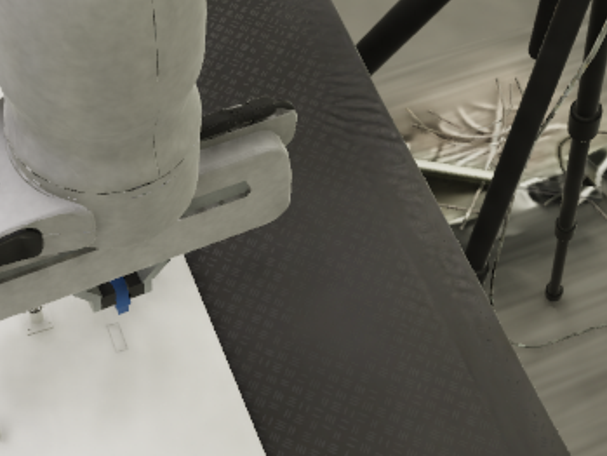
**Of the spot at pixel [58, 79] and the spot at pixel [453, 126], which one is farther from the camera?**
spot at pixel [453, 126]

**From where the camera is, is the spot at pixel [131, 279] the more distant one compared to the spot at pixel [501, 296]?**
Nope.

**Is the spot at pixel [557, 207] more distant from the camera than 0.9 m?**
Yep.

